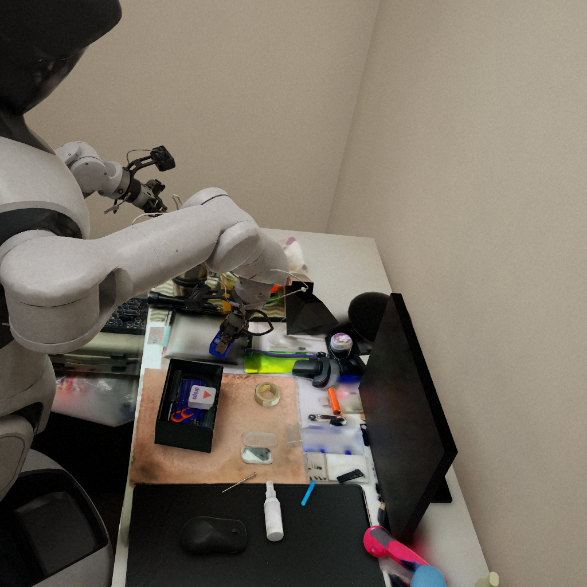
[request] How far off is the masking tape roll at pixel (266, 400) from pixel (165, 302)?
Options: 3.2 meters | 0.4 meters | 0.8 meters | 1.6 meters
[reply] 0.4 meters
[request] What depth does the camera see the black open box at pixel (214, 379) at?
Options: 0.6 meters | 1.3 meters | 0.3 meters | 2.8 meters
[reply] 1.3 meters
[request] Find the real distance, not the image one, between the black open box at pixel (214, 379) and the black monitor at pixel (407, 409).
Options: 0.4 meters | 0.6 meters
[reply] 0.4 meters
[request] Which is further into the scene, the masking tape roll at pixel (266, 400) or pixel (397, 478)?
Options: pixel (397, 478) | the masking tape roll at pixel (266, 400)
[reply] the masking tape roll at pixel (266, 400)
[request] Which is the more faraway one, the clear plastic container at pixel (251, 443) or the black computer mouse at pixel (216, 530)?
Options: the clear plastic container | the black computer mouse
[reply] the clear plastic container
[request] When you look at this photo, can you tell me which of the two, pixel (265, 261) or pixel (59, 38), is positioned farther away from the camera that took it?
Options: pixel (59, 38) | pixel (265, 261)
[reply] pixel (265, 261)
